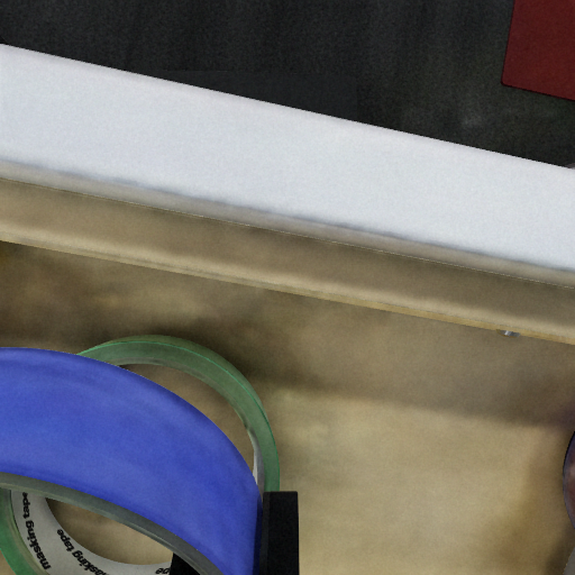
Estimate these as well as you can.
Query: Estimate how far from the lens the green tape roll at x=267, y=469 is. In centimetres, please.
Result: 17.1cm.
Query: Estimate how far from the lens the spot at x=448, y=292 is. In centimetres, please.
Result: 12.0cm.
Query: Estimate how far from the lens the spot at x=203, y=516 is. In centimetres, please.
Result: 7.9cm.
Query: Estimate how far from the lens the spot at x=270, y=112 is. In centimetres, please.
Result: 9.3cm.
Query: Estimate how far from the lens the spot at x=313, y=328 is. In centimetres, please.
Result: 19.8cm.
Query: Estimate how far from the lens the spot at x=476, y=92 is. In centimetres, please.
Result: 96.4cm.
